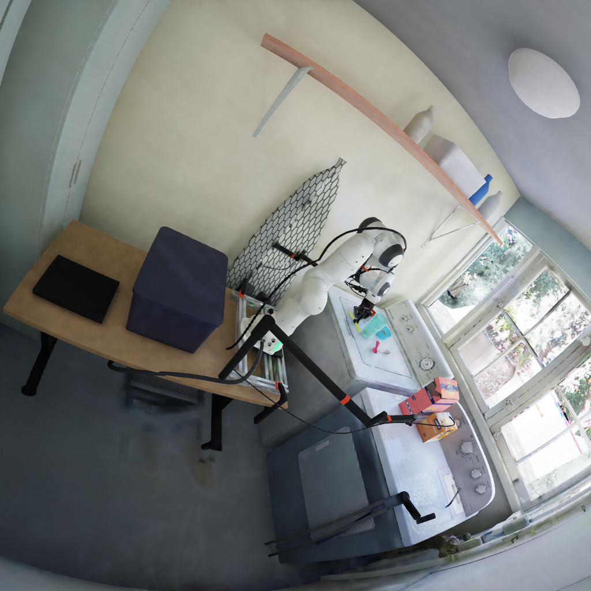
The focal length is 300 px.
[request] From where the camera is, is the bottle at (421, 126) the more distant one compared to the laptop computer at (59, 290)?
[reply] Yes
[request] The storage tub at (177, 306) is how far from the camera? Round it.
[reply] 0.91 metres
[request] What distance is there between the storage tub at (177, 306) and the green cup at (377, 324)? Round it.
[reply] 1.04 metres
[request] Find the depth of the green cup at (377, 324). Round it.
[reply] 1.53 metres
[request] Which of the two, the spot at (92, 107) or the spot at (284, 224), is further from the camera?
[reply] The spot at (284, 224)
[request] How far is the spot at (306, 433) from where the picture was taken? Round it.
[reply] 1.48 metres
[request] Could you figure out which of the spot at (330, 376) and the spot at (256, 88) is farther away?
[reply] The spot at (330, 376)
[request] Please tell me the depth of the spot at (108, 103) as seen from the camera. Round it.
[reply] 0.91 metres
